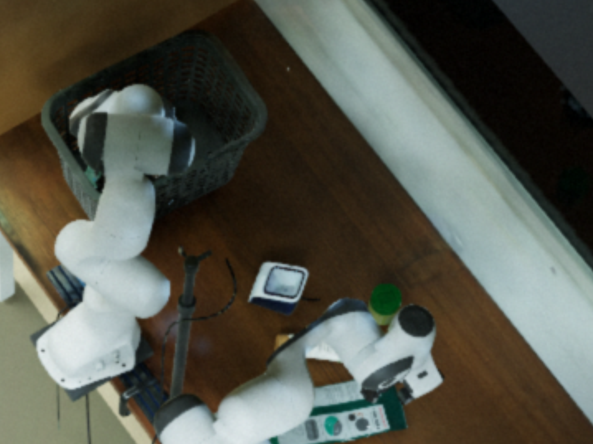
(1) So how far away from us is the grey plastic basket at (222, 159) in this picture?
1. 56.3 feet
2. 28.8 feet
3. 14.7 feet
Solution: 3
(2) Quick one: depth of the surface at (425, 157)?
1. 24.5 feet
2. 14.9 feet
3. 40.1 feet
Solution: 2
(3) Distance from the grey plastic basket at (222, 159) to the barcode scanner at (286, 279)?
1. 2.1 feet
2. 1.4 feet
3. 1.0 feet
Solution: 3
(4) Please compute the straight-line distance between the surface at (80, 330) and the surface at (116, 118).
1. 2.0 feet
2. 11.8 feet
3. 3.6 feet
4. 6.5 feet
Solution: 1
